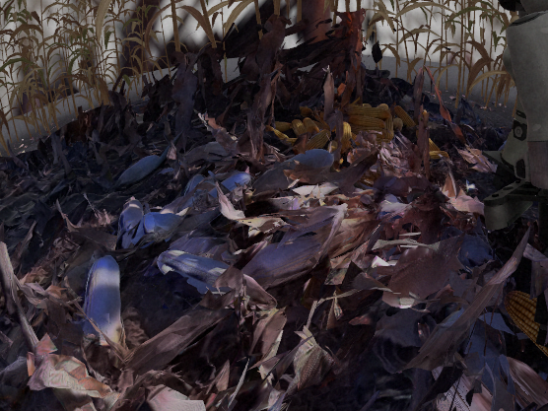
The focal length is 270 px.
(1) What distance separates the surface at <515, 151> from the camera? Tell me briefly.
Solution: The camera is 24.1 inches from the surface at <515, 151>.
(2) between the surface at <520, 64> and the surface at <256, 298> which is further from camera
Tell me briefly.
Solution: That would be the surface at <256, 298>.
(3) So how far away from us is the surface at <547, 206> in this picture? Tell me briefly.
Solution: About 6.7 inches.
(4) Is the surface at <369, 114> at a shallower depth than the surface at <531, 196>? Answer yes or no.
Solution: No
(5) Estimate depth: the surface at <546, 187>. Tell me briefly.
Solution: I'd say 6.5 inches.
